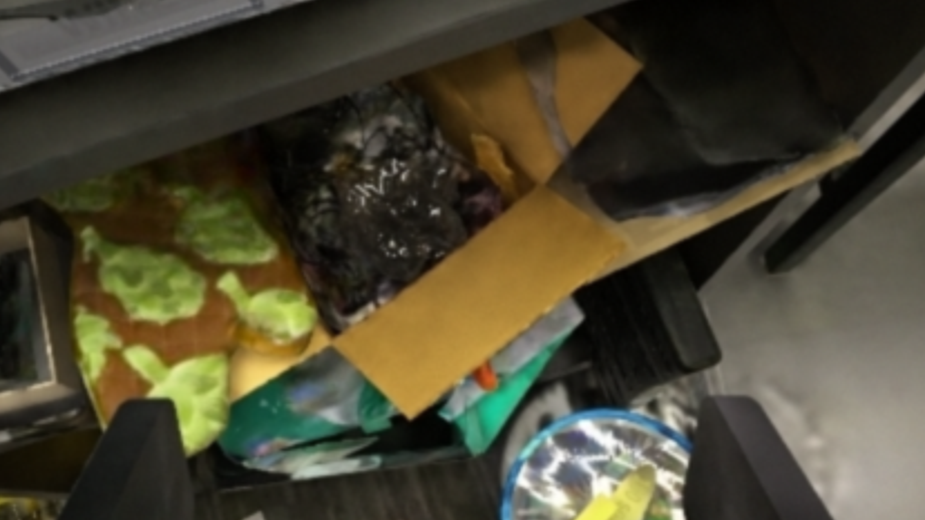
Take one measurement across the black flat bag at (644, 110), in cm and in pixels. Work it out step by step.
True span ≈ 19.8 cm
Opposite edges: (555, 147), (799, 49)
Apparent span = √((799 - 555)² + (147 - 49)²) = 263 px
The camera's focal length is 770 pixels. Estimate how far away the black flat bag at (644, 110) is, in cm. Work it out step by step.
Distance = focal length × true span / apparent span = 770 × 19.8 / 263 = 58.0 cm
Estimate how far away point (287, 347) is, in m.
0.56
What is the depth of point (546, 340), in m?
0.88
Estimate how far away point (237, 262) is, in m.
0.57
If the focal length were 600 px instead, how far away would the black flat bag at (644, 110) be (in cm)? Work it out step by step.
Distance = focal length × true span / apparent span = 600 × 19.8 / 263 = 45.2 cm
